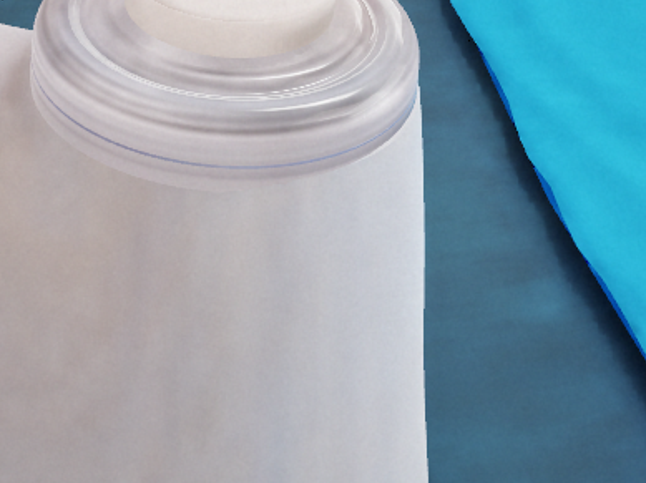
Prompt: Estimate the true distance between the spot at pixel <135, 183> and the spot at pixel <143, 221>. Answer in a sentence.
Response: It's about 0.2 in.

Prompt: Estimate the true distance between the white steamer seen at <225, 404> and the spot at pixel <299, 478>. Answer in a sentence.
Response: It's about 0.7 in.

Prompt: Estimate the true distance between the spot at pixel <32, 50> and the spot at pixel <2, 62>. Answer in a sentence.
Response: It's about 0.5 in.

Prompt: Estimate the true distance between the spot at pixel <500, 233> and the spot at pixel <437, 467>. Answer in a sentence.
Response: It's about 3.0 in.

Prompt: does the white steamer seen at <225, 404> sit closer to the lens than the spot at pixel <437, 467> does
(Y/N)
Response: Y

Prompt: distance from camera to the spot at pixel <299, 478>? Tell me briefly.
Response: Looks like 12.2 in.

